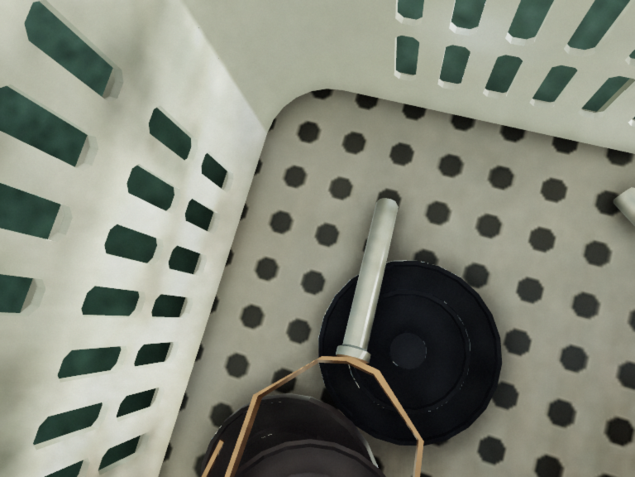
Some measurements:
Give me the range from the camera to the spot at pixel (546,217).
The depth is 18.4 centimeters.
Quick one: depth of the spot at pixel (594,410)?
17.1 centimeters or so.
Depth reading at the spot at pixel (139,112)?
It's 11.7 centimeters away.
